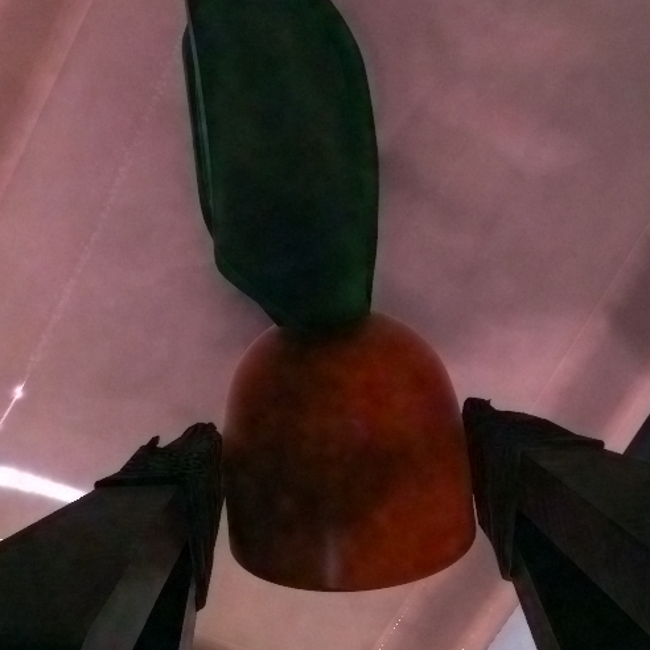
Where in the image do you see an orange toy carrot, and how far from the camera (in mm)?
(374, 416), 118 mm

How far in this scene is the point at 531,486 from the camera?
0.119 m

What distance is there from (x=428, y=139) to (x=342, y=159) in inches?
2.24

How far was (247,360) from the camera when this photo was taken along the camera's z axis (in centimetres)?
12.9

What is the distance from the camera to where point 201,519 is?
0.124m

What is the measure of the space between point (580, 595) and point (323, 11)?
92mm

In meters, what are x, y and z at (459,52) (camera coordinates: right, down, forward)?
(0.025, -0.052, 0.167)

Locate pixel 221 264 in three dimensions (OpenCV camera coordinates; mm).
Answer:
(-13, -8, 110)

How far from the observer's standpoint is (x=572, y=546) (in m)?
0.106

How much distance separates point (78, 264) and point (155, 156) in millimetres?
27

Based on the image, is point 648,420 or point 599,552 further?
point 648,420

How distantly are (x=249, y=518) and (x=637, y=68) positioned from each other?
0.115 meters

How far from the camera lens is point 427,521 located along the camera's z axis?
12.2cm

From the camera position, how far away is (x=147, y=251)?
0.172 meters

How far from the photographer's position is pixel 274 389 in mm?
121

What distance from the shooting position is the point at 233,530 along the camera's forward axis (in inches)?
5.17
